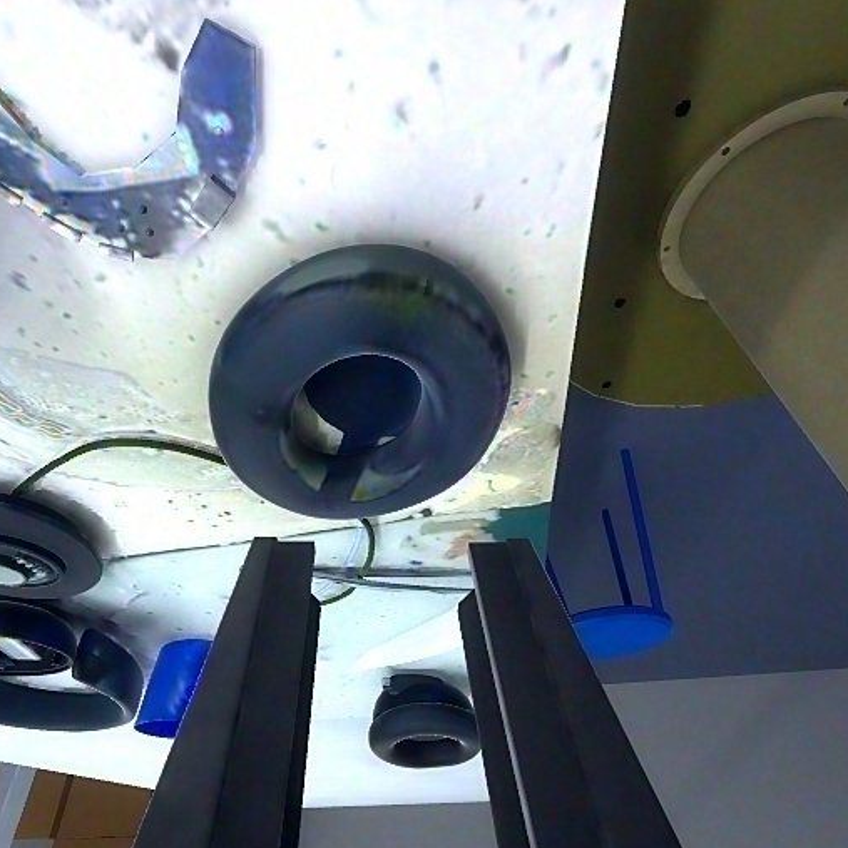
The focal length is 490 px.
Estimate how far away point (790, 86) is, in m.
0.410
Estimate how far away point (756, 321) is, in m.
0.399
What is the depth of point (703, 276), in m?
0.468
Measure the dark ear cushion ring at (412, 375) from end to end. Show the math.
Physical span ≈ 8.2 cm
Endpoints: (212, 431), (505, 333)
Span in the image = √((505 − 212)² + (431 − 333)²) = 309 px
